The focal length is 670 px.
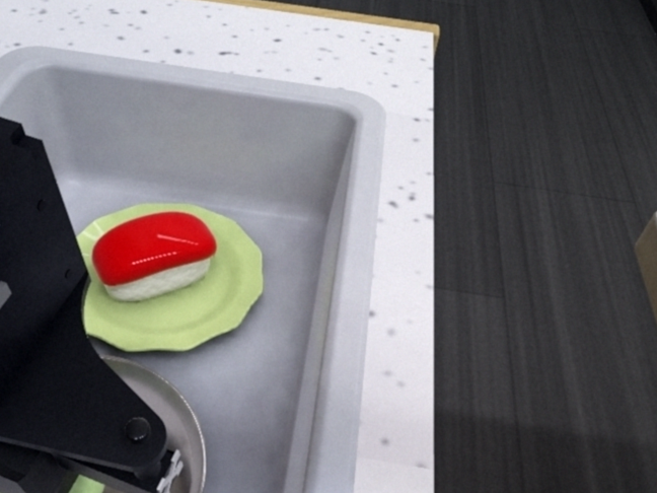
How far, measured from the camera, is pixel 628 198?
1.235 m

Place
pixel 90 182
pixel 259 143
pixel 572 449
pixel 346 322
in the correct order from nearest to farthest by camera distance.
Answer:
pixel 346 322, pixel 259 143, pixel 90 182, pixel 572 449

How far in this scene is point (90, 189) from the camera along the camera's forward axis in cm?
35.5

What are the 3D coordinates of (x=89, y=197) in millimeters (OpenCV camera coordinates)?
(-127, -26, 352)

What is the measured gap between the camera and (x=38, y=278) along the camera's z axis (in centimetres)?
14.1

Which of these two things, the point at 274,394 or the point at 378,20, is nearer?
the point at 274,394

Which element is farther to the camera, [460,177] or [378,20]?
[460,177]

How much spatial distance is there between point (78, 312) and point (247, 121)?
0.187 meters

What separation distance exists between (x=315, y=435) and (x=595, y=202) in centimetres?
113.7

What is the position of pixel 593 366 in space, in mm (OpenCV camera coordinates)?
(367, 167, 947)

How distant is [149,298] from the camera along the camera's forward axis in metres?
0.302

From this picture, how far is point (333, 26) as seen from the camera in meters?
0.378

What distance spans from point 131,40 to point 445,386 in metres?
0.673

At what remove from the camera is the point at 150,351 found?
287mm

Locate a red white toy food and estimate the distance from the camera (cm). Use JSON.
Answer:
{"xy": [142, 268], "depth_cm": 28.2}

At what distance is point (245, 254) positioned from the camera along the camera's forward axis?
0.322 meters

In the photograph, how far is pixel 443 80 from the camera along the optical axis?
1465mm

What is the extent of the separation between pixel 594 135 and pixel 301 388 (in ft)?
4.128
